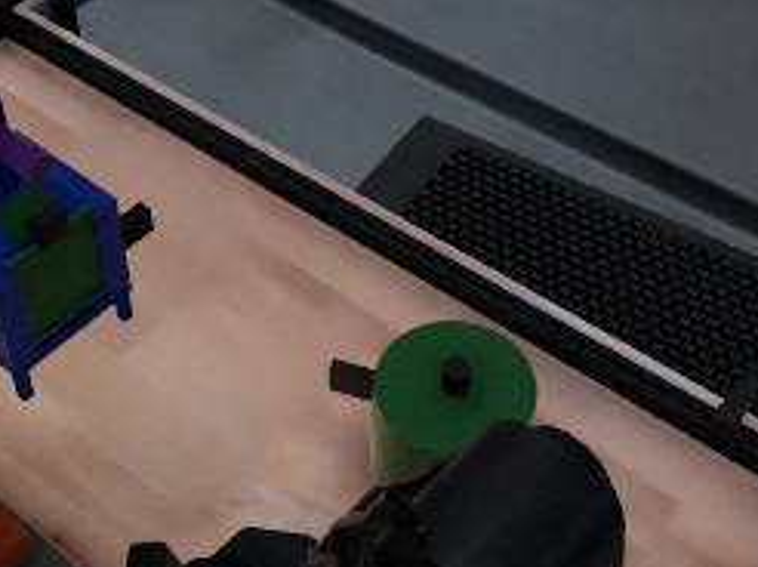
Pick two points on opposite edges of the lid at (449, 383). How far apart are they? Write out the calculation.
True size ≈ 10.5 cm
Edge pixels: (379, 411), (523, 355)
Size in the image = √((523 - 379)² + (411 - 355)²) = 155 px
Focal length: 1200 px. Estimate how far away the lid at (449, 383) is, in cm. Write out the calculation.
Depth = focal length × true size / size in the image = 1200 × 10.5 / 155 = 81.3 cm
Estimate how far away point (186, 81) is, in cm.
243.8
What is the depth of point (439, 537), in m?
0.362
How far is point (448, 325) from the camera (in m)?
0.815
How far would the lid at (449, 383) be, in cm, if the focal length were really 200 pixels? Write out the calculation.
Depth = focal length × true size / size in the image = 200 × 10.5 / 155 = 13.5 cm
